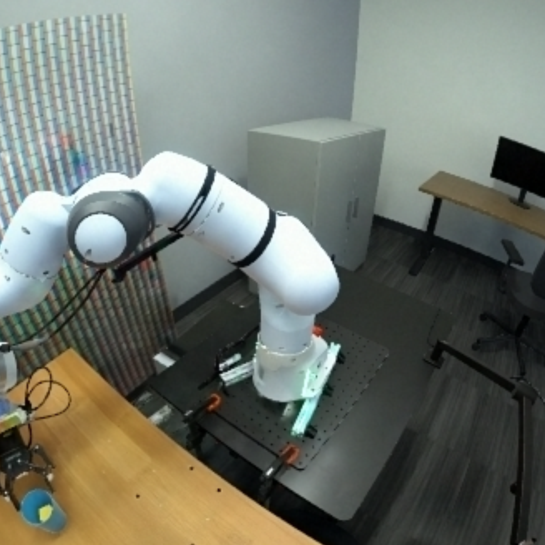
From the camera, how far is the blue cup at 29,505?
The camera is separated from the blue cup at 29,505 by 0.471 m.
the point at 358,421 or the point at 5,490 nearer to camera
Of the two, the point at 358,421 and the point at 5,490, the one nearest the camera is the point at 5,490.
How far does the camera sit from the point at 477,522?
The camera is separated from the point at 477,522 by 1.070 m.
